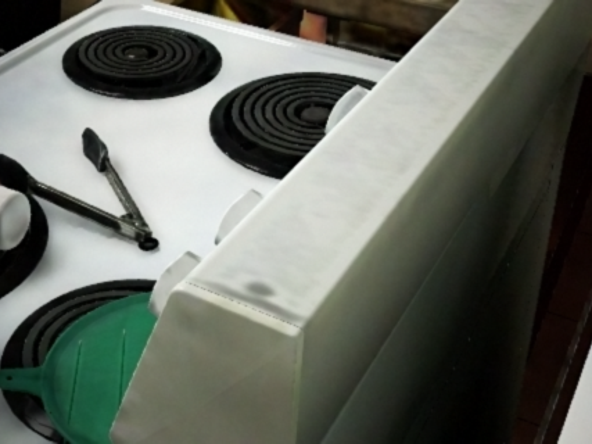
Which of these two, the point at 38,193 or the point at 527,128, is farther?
the point at 38,193

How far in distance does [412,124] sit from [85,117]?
1.871 feet

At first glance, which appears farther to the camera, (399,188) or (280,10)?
(280,10)

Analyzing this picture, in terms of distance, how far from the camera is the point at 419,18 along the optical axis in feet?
4.47

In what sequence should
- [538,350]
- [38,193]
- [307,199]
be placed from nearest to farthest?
[307,199], [38,193], [538,350]

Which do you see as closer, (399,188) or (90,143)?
(399,188)

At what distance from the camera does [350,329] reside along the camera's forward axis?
0.49 metres

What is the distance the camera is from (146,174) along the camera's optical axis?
3.185 ft

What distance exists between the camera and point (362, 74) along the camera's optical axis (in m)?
1.17

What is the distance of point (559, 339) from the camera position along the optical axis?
209.1 centimetres

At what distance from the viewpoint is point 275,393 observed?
44.4 cm

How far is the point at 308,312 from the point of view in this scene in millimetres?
433

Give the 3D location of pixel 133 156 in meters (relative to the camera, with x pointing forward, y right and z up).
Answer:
(0.998, -0.169, 0.069)

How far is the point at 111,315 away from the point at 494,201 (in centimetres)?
32.3

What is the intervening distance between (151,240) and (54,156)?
188mm

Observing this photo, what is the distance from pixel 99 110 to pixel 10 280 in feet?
1.03

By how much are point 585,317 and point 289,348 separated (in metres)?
1.76

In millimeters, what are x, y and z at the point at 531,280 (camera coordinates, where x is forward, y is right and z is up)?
(1171, 287, -72)

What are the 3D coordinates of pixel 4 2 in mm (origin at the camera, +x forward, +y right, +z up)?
(1435, -438, 331)

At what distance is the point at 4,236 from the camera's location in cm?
81.1

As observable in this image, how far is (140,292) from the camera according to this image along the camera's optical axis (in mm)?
793

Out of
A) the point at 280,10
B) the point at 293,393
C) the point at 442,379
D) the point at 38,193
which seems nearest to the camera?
the point at 293,393

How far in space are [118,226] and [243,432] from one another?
17.17 inches
